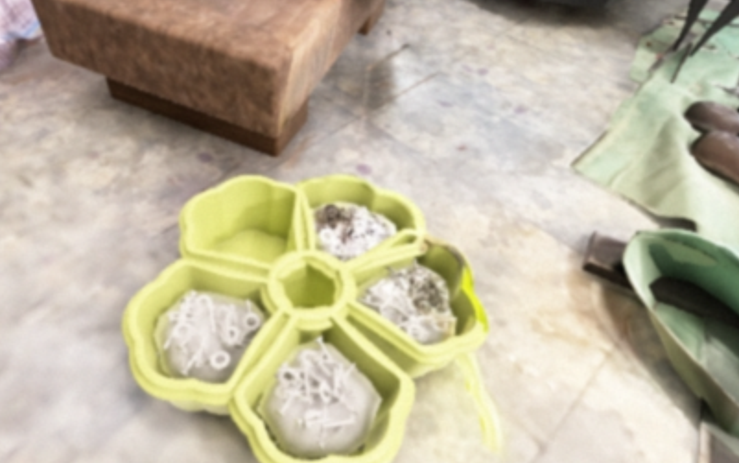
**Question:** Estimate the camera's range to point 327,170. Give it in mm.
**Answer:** Estimated at 462 millimeters.

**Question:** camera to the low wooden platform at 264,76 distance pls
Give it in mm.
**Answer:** 341 millimeters or so.

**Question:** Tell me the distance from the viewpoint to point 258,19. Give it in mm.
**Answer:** Depth: 373 millimeters.

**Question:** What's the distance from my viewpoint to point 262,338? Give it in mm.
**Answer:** I'd say 270 millimeters.

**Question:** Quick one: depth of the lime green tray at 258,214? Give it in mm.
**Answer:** Roughly 381 millimeters from the viewpoint.

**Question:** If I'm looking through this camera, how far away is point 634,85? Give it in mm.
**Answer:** It's roughly 657 millimeters from the lens.

